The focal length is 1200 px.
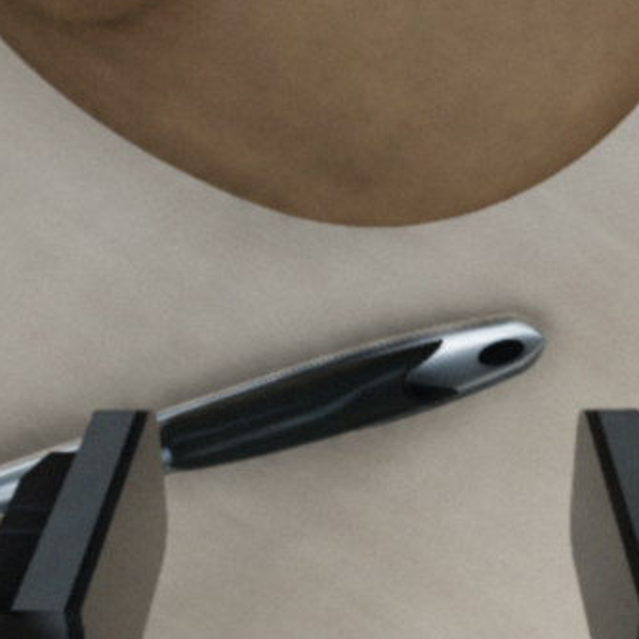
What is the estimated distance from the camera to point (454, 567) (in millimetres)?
308

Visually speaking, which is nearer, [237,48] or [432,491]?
[237,48]

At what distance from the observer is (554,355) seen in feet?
0.949

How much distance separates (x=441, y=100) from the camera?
6.41 inches

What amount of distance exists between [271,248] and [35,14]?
4.69 inches

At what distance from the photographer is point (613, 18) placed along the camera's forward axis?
0.162m

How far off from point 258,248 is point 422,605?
10.3 cm

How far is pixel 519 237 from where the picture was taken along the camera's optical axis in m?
0.281

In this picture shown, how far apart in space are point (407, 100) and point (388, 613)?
0.184m

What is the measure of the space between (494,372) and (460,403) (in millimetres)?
14

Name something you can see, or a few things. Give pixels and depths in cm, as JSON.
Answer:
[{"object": "metal ladle", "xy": [308, 416], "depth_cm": 27.8}]

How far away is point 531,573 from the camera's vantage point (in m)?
0.307

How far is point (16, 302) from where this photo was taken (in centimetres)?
29.3

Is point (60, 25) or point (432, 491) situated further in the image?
point (432, 491)

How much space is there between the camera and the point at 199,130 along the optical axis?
0.573 feet

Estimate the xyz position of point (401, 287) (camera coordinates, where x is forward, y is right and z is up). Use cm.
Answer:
(28.6, 2.0, 0.8)

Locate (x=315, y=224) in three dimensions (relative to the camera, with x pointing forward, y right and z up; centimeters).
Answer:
(28.2, -0.1, 2.2)

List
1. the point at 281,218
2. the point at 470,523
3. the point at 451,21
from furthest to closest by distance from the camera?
1. the point at 470,523
2. the point at 281,218
3. the point at 451,21
